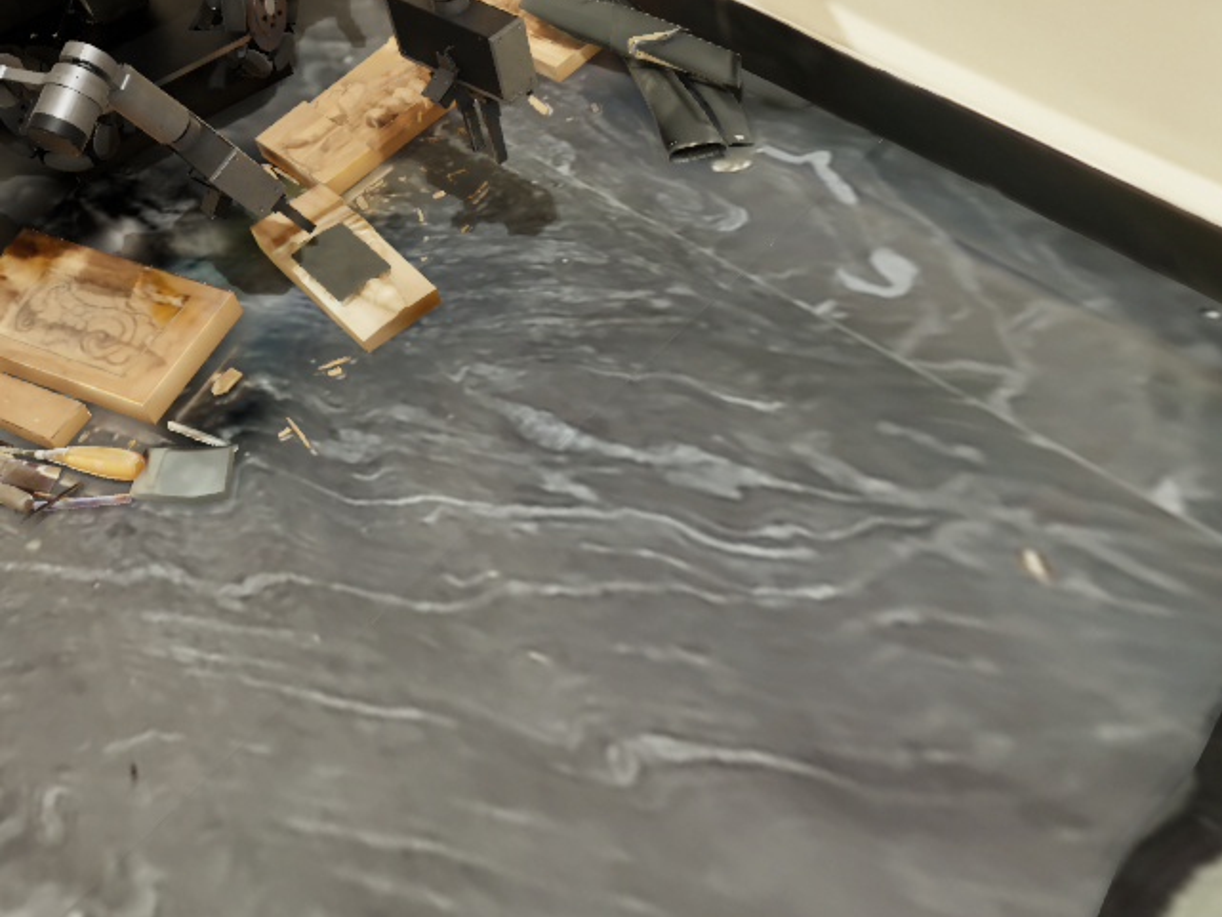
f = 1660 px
What is the maximum extent of the grey whetstone seen at (214, 469) in m? 0.10
How far does the camera sit from the dark grey rolled sheets seen at (635, 25) in m? 2.01
